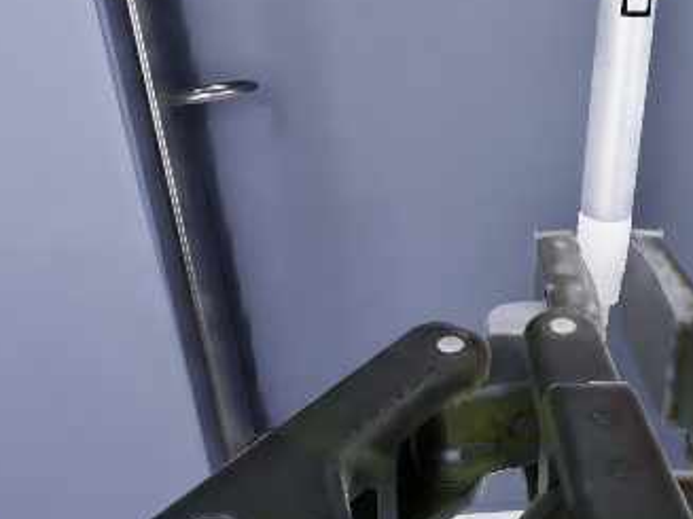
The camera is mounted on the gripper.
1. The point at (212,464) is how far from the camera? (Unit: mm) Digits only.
234
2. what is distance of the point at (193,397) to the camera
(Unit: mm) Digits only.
225
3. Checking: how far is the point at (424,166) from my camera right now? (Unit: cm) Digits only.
22.4
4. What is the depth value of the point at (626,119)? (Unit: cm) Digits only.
14.2
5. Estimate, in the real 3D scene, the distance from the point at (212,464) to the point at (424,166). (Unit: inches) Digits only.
4.0
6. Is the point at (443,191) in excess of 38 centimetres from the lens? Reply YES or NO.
NO
